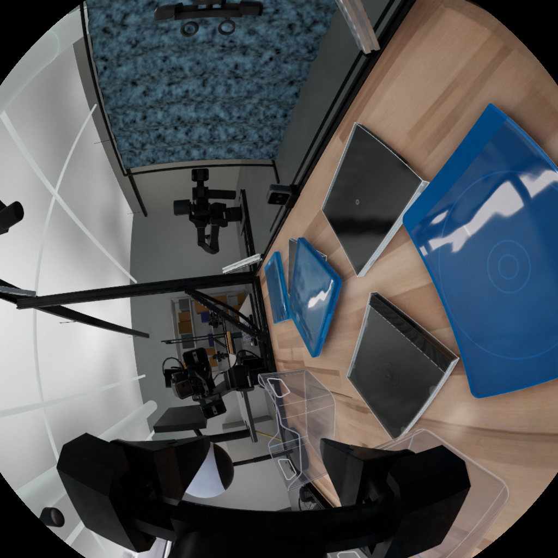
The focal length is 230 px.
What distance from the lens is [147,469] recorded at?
7.4cm

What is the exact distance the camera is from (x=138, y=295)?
704 mm

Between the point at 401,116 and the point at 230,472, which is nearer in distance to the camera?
the point at 401,116

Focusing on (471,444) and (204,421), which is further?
(204,421)

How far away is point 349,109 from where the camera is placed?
0.239m

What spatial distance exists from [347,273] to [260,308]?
52.6 cm

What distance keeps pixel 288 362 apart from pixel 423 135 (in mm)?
589

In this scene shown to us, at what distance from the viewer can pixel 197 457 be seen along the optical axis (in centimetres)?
11.4

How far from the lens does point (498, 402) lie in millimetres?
104

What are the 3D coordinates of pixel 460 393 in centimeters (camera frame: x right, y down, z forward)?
(15.7, 9.9, 14.3)

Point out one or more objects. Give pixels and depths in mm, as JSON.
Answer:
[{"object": "clear plastic bin", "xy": [315, 408], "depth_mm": 351}, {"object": "blue jewel case", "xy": [316, 310], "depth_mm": 362}, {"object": "dark jewel case", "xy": [368, 209], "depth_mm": 235}, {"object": "black jewel case", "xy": [397, 393], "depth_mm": 210}]

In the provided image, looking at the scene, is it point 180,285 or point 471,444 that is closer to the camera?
point 471,444

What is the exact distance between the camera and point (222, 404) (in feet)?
1.766

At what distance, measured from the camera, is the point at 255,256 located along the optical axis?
0.739 metres

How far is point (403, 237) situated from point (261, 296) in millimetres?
644

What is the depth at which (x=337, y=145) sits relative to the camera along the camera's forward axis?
11.17 inches

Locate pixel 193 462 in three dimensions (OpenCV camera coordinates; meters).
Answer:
(-0.053, 0.115, 0.108)

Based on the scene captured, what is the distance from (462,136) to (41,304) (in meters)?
1.170
